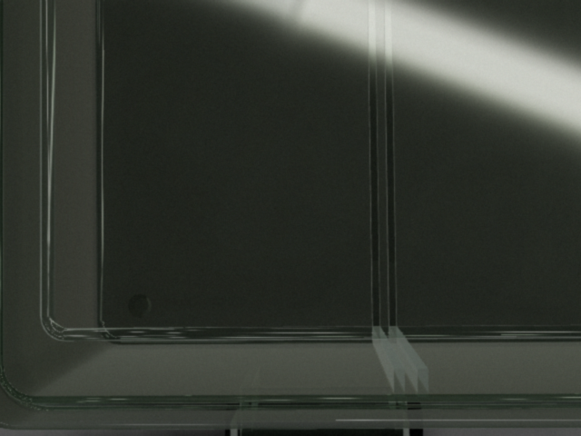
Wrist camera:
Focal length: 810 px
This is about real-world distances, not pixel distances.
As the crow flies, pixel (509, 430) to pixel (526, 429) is three millimetres.
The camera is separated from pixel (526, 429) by one hundred thirty-six millimetres.
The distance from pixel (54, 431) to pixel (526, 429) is eighty millimetres.
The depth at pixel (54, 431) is one hundred thirty-nine millimetres.
